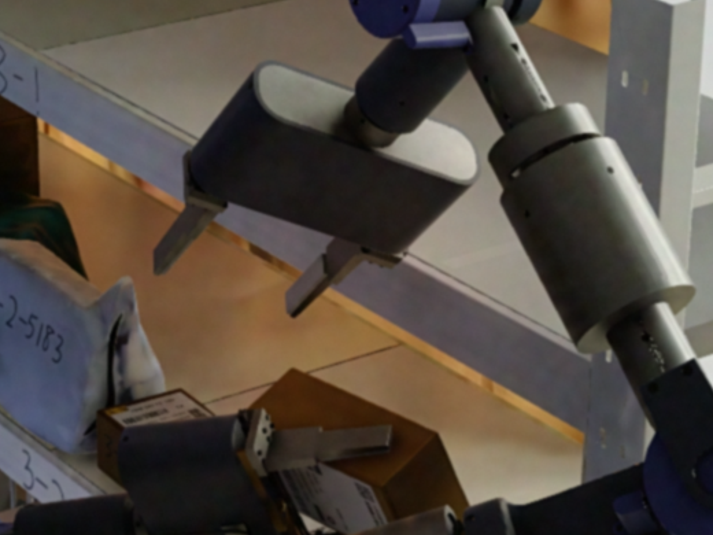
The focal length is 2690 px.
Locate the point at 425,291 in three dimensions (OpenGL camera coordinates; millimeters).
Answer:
(46, -16, -1806)

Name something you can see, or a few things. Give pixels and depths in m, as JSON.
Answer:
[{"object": "white bagged parcel", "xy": [45, 383], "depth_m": 2.344}]

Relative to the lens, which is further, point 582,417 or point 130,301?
point 130,301

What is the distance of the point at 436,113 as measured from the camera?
208.3 centimetres

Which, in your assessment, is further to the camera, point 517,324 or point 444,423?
point 444,423

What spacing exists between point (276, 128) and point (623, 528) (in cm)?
37.4

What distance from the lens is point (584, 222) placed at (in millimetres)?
1424

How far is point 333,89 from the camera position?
5.348 feet

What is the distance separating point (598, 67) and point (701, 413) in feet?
3.054

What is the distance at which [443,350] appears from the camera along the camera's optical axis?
1804 mm

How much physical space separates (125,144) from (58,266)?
0.315 m

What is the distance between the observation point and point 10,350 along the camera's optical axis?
7.812ft

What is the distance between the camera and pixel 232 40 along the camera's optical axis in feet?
7.328

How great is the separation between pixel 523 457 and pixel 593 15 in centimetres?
38.8

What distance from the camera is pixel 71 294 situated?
2.327m

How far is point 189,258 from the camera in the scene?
2738mm

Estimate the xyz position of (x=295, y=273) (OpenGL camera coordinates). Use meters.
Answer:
(-0.064, -0.006, -2.816)
